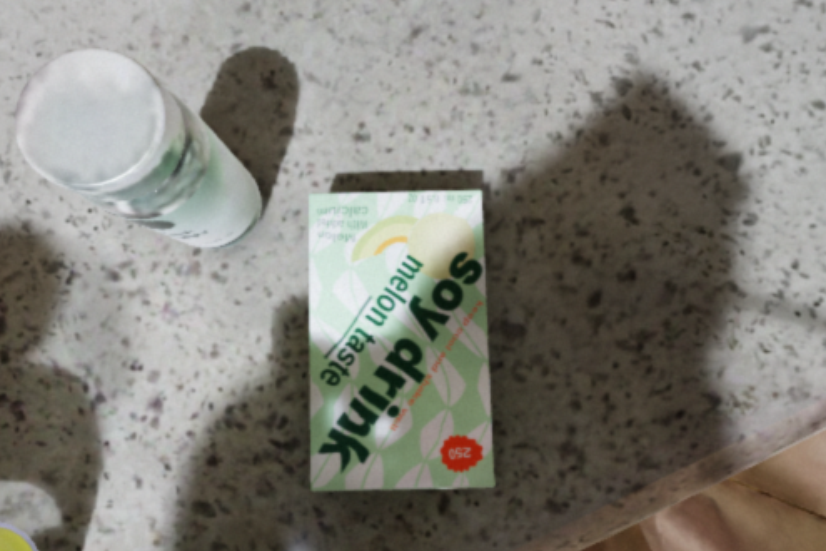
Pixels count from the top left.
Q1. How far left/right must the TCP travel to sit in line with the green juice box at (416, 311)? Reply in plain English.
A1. The left/right displacement of the green juice box at (416, 311) relative to the tool tip is 1.0 centimeters to the right.

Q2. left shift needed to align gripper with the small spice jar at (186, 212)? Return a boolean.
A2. True

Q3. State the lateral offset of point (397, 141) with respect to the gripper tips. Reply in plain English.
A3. Laterally, point (397, 141) lies away from the gripper tips by 0.4 centimeters to the right.

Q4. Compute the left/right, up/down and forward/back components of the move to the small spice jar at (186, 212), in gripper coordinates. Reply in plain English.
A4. In the end effector's own frame, reaching the small spice jar at (186, 212) takes a move of 6.5 centimeters to the left, 8.2 centimeters up and 5.0 centimeters forward.

